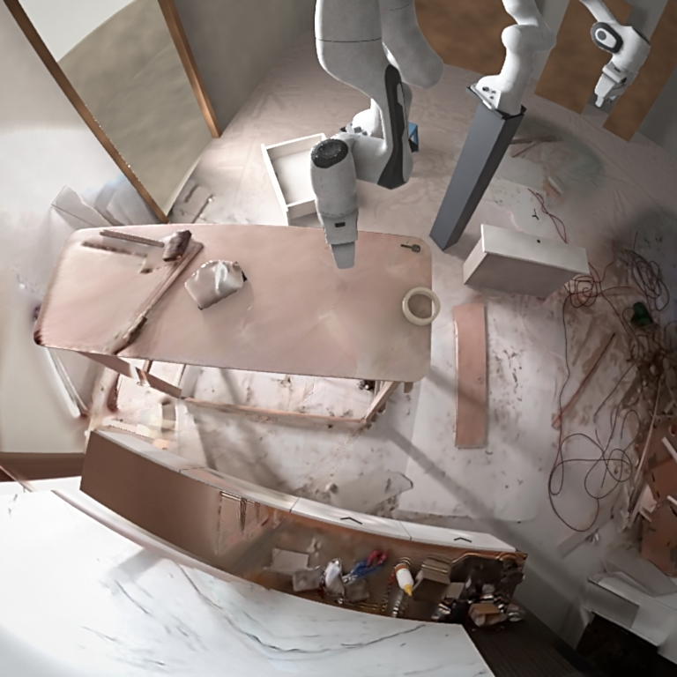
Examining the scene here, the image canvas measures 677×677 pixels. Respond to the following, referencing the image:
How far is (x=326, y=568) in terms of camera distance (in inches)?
46.70

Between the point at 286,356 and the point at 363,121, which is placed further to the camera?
the point at 363,121

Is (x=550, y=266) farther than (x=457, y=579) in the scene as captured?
Yes

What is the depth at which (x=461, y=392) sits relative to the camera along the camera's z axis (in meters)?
1.847

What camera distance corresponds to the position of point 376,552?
120.4 cm

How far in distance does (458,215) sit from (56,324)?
188.9 centimetres

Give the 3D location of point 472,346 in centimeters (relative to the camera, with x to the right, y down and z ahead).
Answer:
(78.7, 4.9, 191.4)

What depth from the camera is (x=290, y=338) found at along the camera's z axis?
0.825 metres

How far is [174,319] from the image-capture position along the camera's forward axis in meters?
0.846

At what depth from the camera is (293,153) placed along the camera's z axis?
7.598ft

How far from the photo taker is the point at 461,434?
5.863 feet

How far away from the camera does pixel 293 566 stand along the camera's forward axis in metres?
1.198

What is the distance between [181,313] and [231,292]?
158 millimetres

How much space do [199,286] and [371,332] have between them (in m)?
0.440

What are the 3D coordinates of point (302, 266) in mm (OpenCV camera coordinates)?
(-92, -186, 875)

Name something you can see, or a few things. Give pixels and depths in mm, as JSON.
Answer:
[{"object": "white box", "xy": [503, 253], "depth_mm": 1583}, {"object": "pinkish-brown plank", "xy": [474, 358], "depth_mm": 1896}, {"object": "wooden workbench", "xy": [97, 285], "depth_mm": 883}, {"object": "crumpled bag", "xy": [225, 280], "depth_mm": 823}]

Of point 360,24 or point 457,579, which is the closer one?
point 360,24

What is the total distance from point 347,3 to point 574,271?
1840mm
